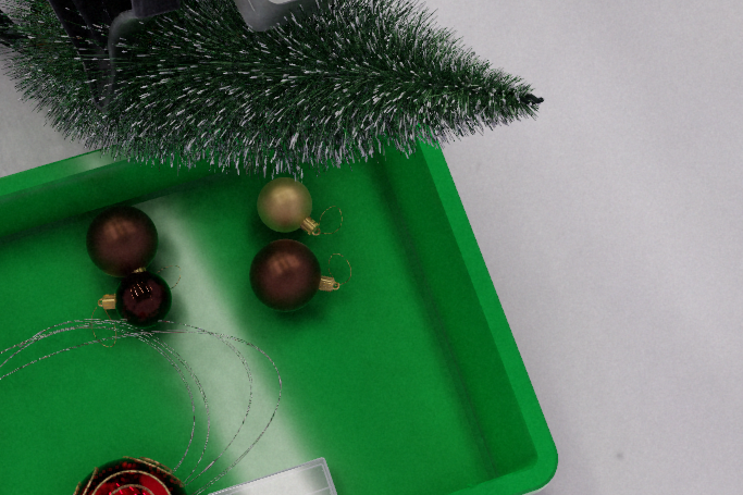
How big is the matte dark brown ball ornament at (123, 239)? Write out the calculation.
Actual size ≈ 3.9 cm
Edge pixels: (87, 250), (156, 230)
Size in pixels = √((156 - 87)² + (250 - 230)²) = 72 px
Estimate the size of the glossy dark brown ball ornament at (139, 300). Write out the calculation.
Actual size ≈ 3.1 cm
Edge pixels: (122, 318), (162, 278)
Size in pixels = √((162 - 122)² + (318 - 278)²) = 57 px
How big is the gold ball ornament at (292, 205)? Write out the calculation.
Actual size ≈ 3.1 cm
Edge pixels: (256, 202), (312, 207)
Size in pixels = √((312 - 256)² + (207 - 202)²) = 56 px
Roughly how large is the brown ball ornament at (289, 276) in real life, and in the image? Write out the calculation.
Actual size ≈ 3.9 cm
Edge pixels: (260, 302), (315, 254)
Size in pixels = √((315 - 260)² + (302 - 254)²) = 73 px
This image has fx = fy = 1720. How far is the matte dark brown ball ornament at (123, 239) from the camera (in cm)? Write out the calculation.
Distance = focal length · actual size / size in pixels = 1720 · 3.9 / 72 = 93.2 cm
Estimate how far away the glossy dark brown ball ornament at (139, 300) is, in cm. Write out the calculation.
Distance = focal length · actual size / size in pixels = 1720 · 3.1 / 57 = 93.5 cm
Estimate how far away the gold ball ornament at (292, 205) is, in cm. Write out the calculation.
Distance = focal length · actual size / size in pixels = 1720 · 3.1 / 56 = 95.2 cm
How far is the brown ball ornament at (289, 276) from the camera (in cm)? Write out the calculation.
Distance = focal length · actual size / size in pixels = 1720 · 3.9 / 73 = 91.9 cm
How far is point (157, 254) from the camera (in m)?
0.969
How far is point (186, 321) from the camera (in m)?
0.956
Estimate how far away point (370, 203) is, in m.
0.985
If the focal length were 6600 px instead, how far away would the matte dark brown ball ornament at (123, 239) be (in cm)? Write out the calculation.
Distance = focal length · actual size / size in pixels = 6600 · 3.9 / 72 = 357.5 cm
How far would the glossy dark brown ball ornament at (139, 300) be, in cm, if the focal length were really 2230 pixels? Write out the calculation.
Distance = focal length · actual size / size in pixels = 2230 · 3.1 / 57 = 121.3 cm
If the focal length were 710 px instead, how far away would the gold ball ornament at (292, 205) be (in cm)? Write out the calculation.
Distance = focal length · actual size / size in pixels = 710 · 3.1 / 56 = 39.3 cm
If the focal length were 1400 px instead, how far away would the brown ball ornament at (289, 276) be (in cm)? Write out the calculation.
Distance = focal length · actual size / size in pixels = 1400 · 3.9 / 73 = 74.8 cm
